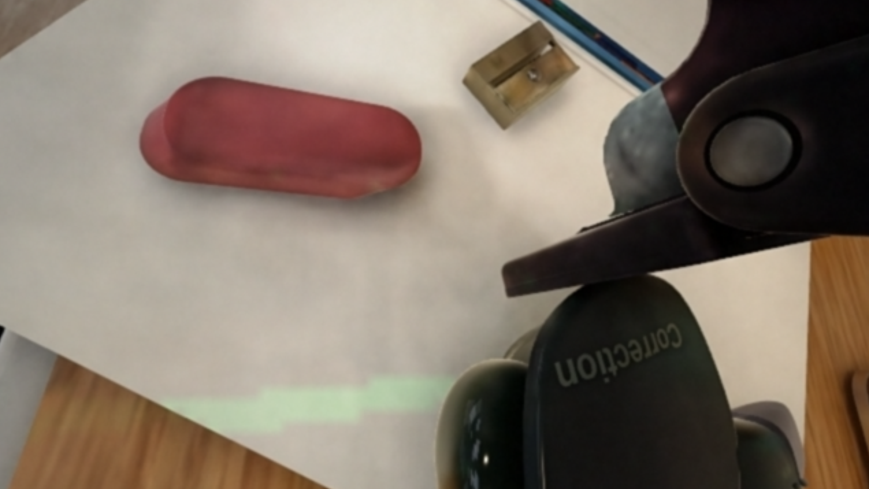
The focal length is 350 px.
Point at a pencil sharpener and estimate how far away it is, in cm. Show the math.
Location: (507, 71)
Opposite edges: (480, 103), (558, 45)
Size in pixels = √((558 - 480)² + (103 - 45)²) = 97 px
True size ≈ 3.1 cm
Distance from the camera = focal length · true size / size in pixels = 350 · 3.1 / 97 = 11.2 cm
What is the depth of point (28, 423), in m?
0.084
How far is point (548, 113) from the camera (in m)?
0.113
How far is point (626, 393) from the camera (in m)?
0.046
